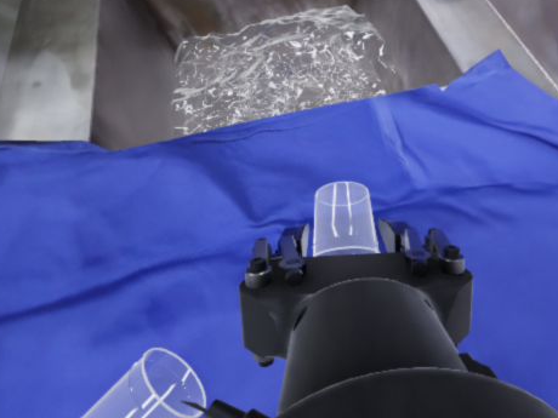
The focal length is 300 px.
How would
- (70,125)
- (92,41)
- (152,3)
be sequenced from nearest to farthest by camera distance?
(70,125) → (92,41) → (152,3)

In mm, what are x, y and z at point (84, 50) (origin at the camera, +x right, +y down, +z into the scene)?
(-202, -180, 383)

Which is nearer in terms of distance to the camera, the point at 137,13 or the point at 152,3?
the point at 137,13

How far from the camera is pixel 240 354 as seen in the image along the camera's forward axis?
231mm

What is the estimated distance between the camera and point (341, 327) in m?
0.071

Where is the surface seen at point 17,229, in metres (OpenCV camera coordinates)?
(-0.192, 0.012, 0.297)

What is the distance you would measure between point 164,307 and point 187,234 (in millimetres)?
55

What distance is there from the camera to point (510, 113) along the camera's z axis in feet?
0.839

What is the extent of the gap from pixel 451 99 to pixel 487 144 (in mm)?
63

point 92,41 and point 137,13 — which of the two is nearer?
point 92,41

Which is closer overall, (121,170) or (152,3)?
(121,170)

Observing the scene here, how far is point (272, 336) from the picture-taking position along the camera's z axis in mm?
110

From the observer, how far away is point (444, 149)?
10.06 inches

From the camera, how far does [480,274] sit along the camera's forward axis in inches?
8.31

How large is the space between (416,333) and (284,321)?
5.1cm

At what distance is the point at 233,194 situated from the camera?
27.9 cm

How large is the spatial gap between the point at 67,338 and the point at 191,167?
14.8cm

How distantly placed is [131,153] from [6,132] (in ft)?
0.405

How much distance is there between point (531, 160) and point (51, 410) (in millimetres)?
418

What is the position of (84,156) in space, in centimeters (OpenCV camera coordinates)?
(-16.3, -5.1, 32.0)

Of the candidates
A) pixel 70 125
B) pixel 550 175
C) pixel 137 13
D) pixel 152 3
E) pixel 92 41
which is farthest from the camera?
pixel 152 3

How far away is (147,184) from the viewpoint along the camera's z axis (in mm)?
298

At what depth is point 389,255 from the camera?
0.133 meters
